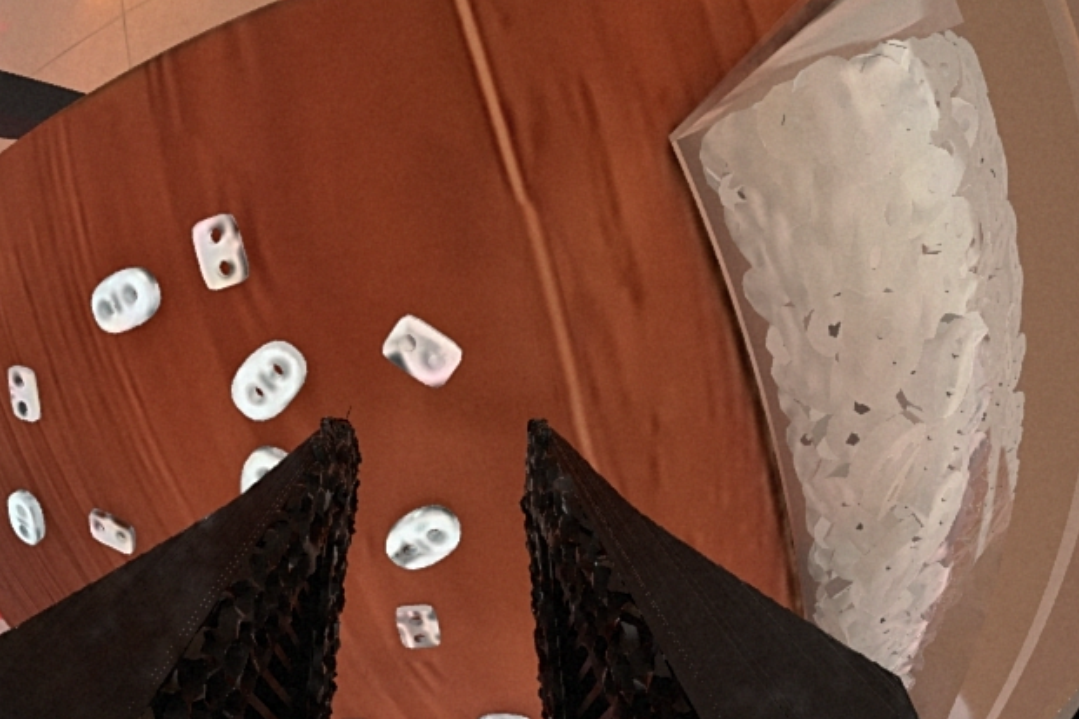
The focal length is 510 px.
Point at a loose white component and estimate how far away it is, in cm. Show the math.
Pixel: (432, 359)
Opposite edges: (391, 331), (452, 371)
Span in pixels = sqrt((452 - 391)**2 + (371 - 331)**2) = 73 px
Actual span ~ 1.8 cm
Depth = focal length * actual span / span in pixels = 510 * 1.8 / 73 = 12.6 cm
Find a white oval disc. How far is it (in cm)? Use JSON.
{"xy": [113, 315], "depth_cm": 11.5}
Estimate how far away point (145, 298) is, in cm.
11.5
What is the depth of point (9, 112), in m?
0.272
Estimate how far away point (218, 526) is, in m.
0.050
